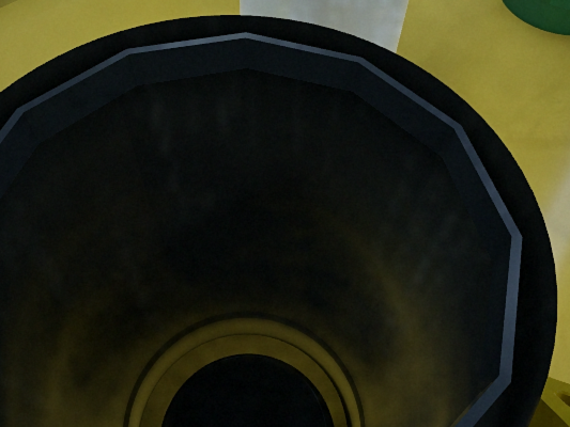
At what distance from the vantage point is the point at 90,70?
0.10 metres

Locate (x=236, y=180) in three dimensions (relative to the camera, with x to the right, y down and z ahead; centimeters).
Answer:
(-1.2, -0.8, 13.8)

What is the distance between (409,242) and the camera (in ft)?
0.40

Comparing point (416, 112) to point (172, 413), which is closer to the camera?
point (416, 112)

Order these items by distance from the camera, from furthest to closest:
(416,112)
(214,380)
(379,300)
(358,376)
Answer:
1. (214,380)
2. (358,376)
3. (379,300)
4. (416,112)

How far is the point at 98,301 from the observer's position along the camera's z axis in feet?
0.46

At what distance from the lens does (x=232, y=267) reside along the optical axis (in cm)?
16.9

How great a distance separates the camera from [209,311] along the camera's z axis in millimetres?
187

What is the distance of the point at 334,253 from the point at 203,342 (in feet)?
0.25

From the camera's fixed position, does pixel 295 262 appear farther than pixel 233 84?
Yes

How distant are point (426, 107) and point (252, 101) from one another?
0.04 m

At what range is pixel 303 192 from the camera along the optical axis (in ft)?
0.45

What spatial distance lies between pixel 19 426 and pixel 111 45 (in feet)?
0.23

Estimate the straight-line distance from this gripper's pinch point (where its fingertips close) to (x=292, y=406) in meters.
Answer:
0.08

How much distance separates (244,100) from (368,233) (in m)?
0.04

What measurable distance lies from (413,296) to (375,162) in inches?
1.26

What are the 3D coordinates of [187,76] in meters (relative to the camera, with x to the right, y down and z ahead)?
(-0.018, -0.025, 0.104)

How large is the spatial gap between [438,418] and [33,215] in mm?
85

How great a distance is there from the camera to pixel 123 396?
0.17 meters

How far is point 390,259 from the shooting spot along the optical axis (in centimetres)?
13.2

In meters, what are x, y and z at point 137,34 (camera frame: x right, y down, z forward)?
(-0.026, -0.032, 0.101)

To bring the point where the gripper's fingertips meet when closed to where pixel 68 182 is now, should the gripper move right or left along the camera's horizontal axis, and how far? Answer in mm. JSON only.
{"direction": "left", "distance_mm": 40}

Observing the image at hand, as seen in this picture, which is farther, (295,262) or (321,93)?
(295,262)

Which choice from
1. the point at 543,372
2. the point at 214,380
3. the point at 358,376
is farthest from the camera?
the point at 214,380

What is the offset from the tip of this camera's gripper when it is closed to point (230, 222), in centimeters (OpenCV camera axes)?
(-1.2, -3.5, 3.6)

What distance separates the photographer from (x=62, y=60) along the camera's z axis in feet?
0.31

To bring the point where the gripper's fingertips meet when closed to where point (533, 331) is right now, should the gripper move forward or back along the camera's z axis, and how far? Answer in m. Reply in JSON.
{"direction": "back", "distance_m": 0.038}
